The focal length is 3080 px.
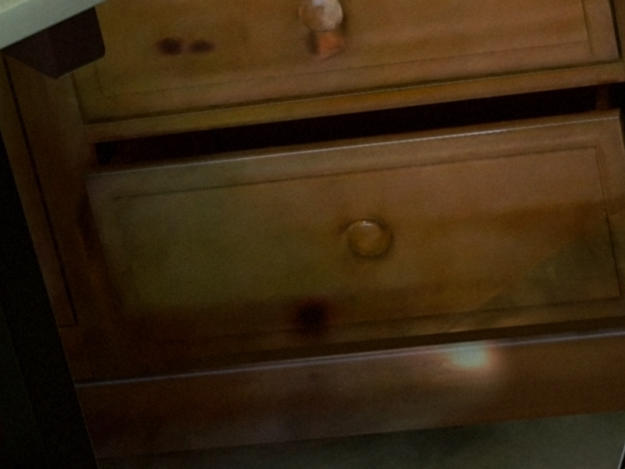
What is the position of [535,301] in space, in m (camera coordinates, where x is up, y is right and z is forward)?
(-0.066, 0.219, 3.018)

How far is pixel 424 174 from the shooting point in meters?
2.96

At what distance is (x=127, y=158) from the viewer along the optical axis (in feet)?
10.14

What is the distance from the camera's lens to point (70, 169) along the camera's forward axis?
3065 millimetres

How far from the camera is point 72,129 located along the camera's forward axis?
3.04 meters

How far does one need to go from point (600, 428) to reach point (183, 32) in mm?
581

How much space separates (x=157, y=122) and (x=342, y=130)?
439mm

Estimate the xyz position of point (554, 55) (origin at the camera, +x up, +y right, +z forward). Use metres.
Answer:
(0.170, 0.230, 2.932)

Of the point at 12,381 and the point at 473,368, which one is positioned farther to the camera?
the point at 473,368

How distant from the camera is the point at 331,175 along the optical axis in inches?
117.19

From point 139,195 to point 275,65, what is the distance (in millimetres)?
188

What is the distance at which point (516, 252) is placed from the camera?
9.816 feet

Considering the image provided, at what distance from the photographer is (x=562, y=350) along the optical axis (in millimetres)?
3087

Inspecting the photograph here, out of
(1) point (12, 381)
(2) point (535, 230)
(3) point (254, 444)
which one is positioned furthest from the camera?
(3) point (254, 444)

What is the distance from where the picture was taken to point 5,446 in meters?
3.02

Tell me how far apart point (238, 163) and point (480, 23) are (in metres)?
0.27

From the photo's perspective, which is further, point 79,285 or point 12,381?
point 79,285

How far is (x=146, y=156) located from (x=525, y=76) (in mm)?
438

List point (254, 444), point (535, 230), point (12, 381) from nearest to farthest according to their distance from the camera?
point (12, 381), point (535, 230), point (254, 444)

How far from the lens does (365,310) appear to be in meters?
3.05

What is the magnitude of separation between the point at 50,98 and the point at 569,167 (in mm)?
515

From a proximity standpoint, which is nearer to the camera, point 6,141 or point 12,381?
point 12,381

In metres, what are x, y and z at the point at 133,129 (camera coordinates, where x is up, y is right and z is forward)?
(0.103, -0.176, 3.033)
